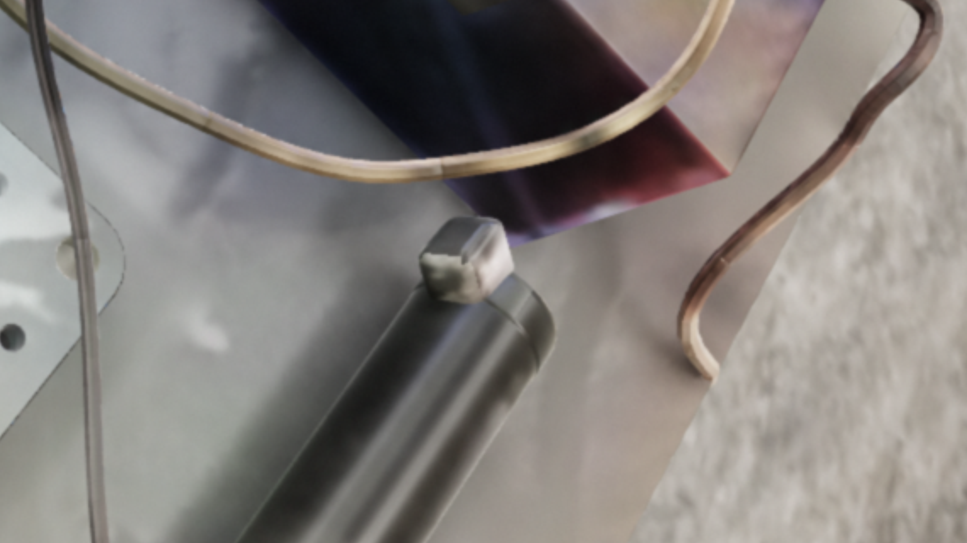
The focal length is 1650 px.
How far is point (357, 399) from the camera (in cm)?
41.4
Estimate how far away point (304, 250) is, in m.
0.446
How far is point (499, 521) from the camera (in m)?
0.463
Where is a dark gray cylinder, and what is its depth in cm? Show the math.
Position in the image: (408, 404)
Endpoints: (325, 415), (453, 498)
Size in pixels = √((453 - 325)² + (498 - 415)²) = 153 px
True size ≈ 3.8 cm
Depth = focal length × true size / size in pixels = 1650 × 3.8 / 153 = 41.0 cm
